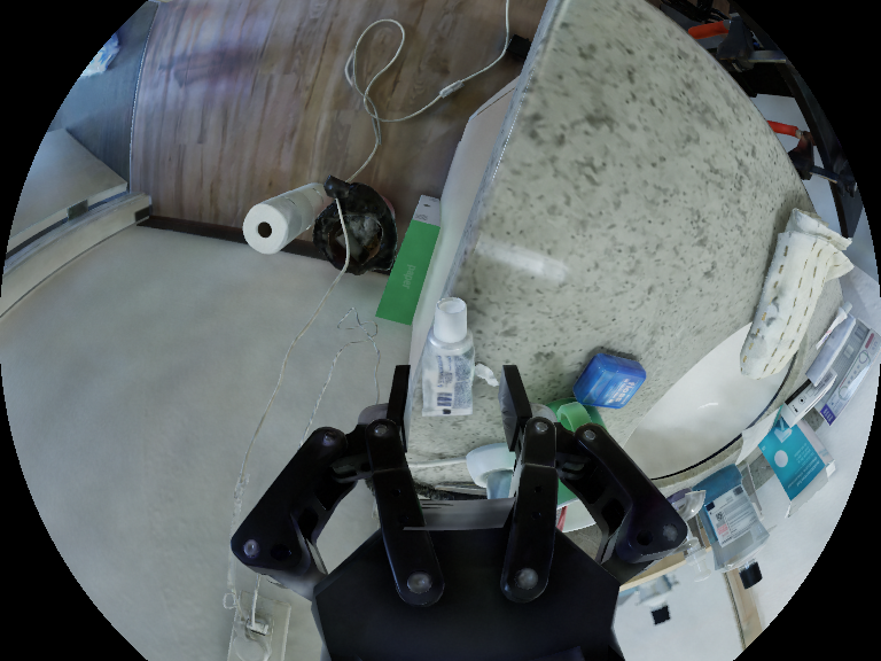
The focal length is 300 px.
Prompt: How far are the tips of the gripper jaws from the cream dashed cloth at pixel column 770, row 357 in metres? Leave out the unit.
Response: 0.298

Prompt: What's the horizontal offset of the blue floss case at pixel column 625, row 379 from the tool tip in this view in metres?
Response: right by 0.125

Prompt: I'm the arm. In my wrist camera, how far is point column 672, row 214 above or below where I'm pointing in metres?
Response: up by 0.089

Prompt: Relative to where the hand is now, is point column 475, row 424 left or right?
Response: right

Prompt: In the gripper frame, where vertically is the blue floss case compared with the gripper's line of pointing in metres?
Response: down by 0.028

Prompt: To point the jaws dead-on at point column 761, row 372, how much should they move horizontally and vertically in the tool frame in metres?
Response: right by 0.297, down by 0.024

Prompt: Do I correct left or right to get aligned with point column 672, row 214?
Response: right

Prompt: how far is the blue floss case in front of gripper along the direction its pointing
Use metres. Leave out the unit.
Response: 0.028

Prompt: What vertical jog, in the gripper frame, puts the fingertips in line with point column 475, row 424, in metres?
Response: down by 0.085

